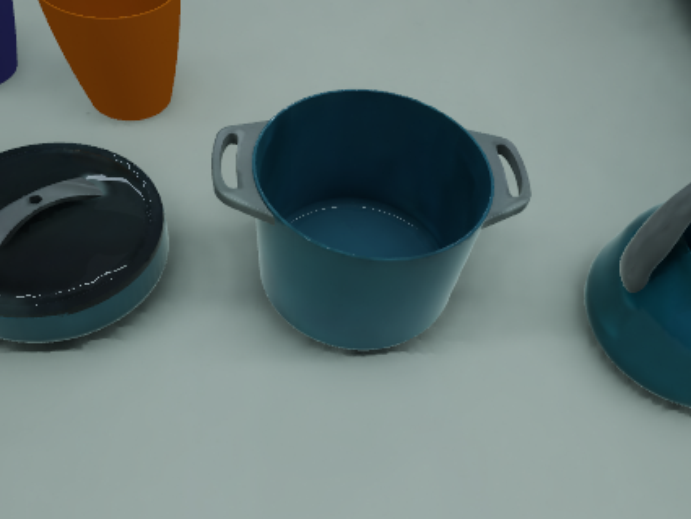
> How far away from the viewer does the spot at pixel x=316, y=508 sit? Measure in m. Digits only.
0.287
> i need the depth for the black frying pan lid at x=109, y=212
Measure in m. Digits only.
0.332
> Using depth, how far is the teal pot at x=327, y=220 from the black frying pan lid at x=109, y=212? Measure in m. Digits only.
0.121
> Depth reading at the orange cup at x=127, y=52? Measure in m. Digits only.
0.381
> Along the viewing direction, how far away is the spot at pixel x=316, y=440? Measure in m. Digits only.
0.307
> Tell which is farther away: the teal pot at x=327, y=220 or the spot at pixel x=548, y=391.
teal pot at x=327, y=220
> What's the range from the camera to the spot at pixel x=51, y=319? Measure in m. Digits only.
0.303
